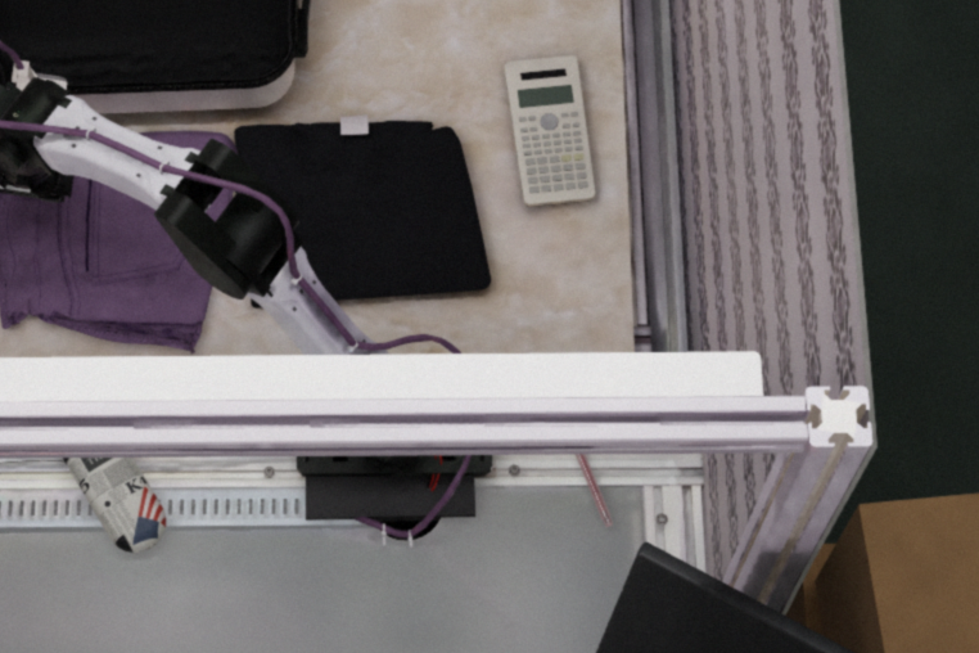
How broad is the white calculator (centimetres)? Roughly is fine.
approximately 8cm
